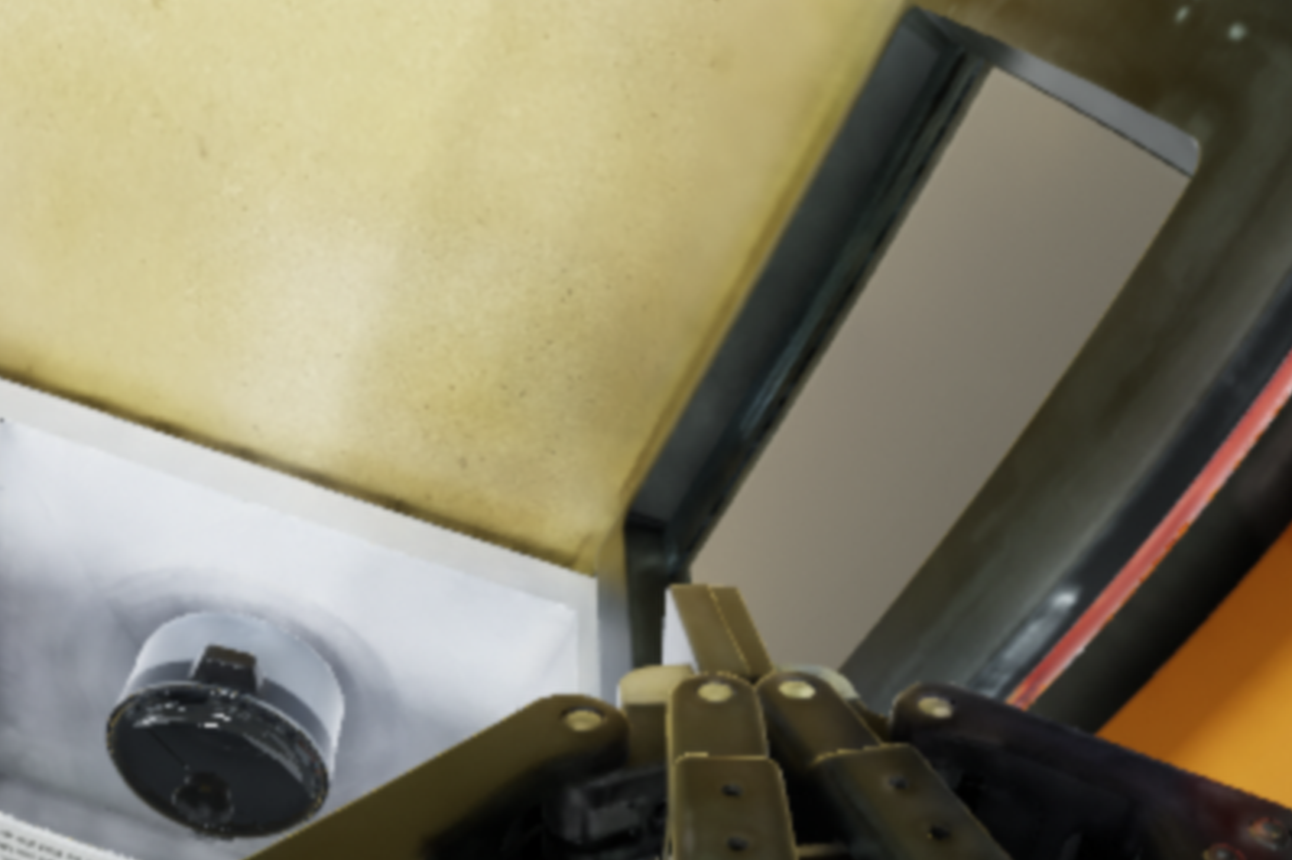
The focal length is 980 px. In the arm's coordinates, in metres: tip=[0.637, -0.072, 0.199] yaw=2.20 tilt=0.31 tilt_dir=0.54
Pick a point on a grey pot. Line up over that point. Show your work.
Grey pot: at (235, 653)
Going straight down, the gripper lands at: (614, 161)
Error right in the image ≈ -0.177 m
Error up in the image ≈ -0.203 m
Image right, in the arm's axes = (cos(yaw), sin(yaw)) = (cos(2.20), sin(2.20)) = (-0.589, 0.808)
Image up, in the arm's axes = (-sin(yaw), cos(yaw)) = (-0.808, -0.589)
Move = error right × image right + error up × image up = -0.177 × (-0.589, 0.808) + (-0.203) × (-0.808, -0.589) = (0.268, -0.023) m
Goal = tip + move = (0.637, -0.072) + (0.268, -0.023) = (0.905, -0.095) m
Length of the move = √(0.268² + (-0.023)²) = 0.269 m
Lined up before the move (within 0.02 m)? 0.269 ≥ 0.02, so no
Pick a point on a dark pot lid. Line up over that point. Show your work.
Dark pot lid: at (274, 770)
Going straight down, the gripper lands at: (614, 161)
Error right in the image ≈ -0.163 m
Error up in the image ≈ -0.262 m
Image right, in the arm's axes = (cos(yaw), sin(yaw)) = (cos(2.20), sin(2.20)) = (-0.589, 0.808)
Image up, in the arm's axes = (-sin(yaw), cos(yaw)) = (-0.808, -0.589)
Move = error right × image right + error up × image up = -0.163 × (-0.589, 0.808) + (-0.262) × (-0.808, -0.589) = (0.308, 0.023) m
Goal = tip + move = (0.637, -0.072) + (0.308, 0.023) = (0.945, -0.049) m
Length of the move = √(0.308² + 0.023²) = 0.309 m
Lined up before the move (within 0.02 m)? 0.309 ≥ 0.02, so no
